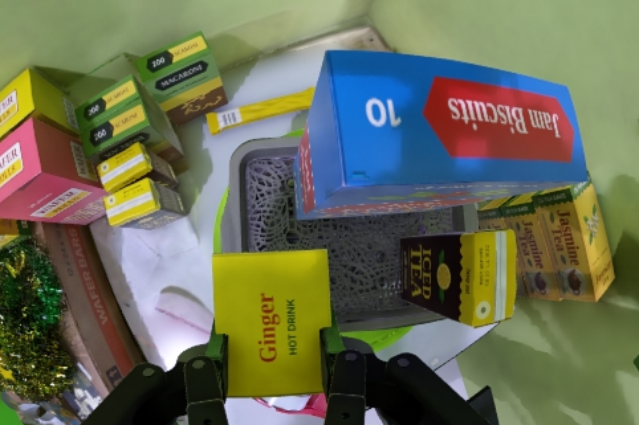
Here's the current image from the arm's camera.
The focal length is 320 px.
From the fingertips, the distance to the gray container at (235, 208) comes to 15 centimetres.
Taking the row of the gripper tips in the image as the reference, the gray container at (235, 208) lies above it.
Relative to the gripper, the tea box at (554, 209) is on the right.
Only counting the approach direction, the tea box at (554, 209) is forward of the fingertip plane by 11 centimetres.
